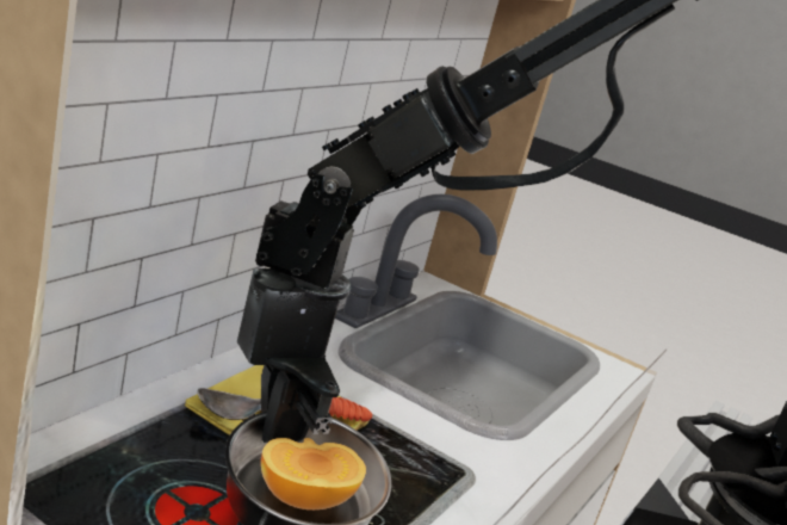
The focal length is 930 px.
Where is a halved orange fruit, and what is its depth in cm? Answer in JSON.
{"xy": [329, 471], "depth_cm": 52.8}
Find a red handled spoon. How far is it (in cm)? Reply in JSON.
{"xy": [242, 407], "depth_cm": 66.6}
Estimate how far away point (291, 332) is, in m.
0.526
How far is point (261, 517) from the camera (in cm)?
50.3
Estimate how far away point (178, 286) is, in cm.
67.5
